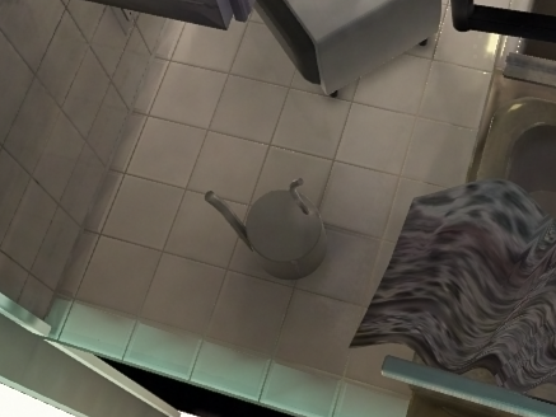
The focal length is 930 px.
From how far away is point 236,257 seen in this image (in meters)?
1.491

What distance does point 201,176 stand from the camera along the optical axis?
154.8cm

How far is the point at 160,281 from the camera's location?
1.493 m

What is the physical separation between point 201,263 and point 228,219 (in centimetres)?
15.3

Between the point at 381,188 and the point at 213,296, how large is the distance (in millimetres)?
317

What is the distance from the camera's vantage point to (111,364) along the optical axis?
1.784 m

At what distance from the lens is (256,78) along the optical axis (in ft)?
5.245

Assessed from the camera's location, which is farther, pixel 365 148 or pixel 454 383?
pixel 365 148

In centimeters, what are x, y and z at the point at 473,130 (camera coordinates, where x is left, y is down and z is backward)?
(-32.0, -12.8, -151.4)

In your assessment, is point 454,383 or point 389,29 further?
point 389,29

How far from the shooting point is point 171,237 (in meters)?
1.517

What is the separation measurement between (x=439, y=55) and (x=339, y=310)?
0.472 meters

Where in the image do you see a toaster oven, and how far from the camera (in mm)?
(344,10), 1394 mm

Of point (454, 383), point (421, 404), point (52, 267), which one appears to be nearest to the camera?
point (454, 383)

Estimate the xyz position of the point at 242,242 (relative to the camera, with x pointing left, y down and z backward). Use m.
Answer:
(0.057, 0.053, -1.498)

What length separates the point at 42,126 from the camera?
4.344ft

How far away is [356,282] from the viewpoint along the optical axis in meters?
1.451

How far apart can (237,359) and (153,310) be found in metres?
0.156
